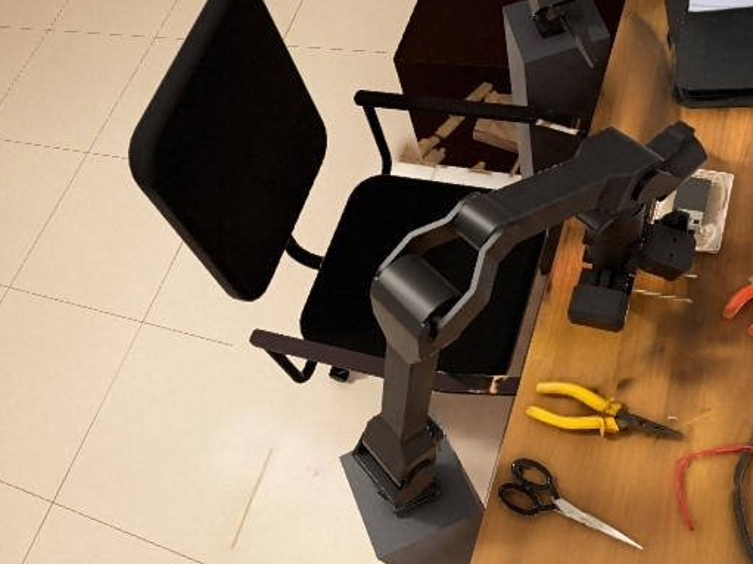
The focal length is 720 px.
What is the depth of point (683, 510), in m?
0.811
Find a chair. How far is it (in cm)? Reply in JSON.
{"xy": [245, 102], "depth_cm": 112.5}
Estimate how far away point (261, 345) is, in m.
1.184
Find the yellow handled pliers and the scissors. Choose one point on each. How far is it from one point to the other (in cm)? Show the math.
Yellow handled pliers: at (594, 423), depth ≈ 86.6 cm
Scissors: at (548, 474), depth ≈ 86.3 cm
Difference in the image plane ≈ 8.3 cm
Depth difference = 86.6 - 86.3 = 0.3 cm
Distance = √(difference in the image plane² + depth difference²) = √(8.3² + 0.3²) = 8.3 cm
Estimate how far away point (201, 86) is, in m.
1.018
